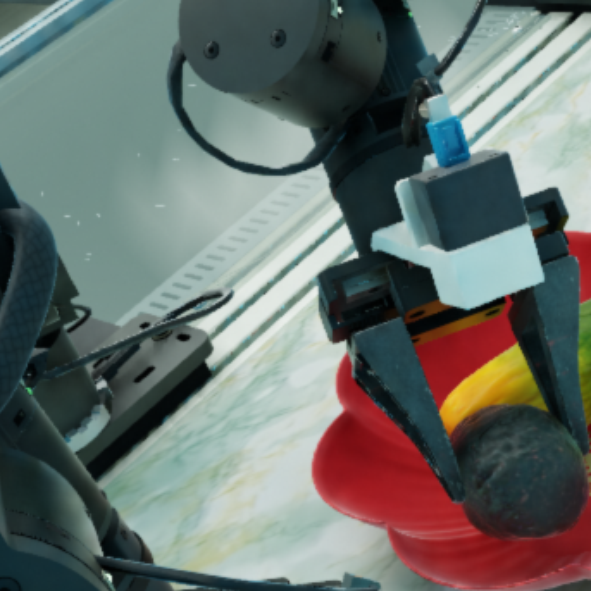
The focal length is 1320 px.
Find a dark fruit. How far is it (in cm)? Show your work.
Position in the image: (533, 498)
Opposite edges: (510, 405), (532, 539)
Size in the image = sqrt((532 - 510)^2 + (539 - 405)^2) = 136 px
Physical size ≈ 5.5 cm
Distance from the camera = focal length * physical size / size in the image = 1320 * 5.5 / 136 = 53.4 cm
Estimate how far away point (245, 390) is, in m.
0.750
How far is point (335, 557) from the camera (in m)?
0.623
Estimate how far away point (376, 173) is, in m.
0.518
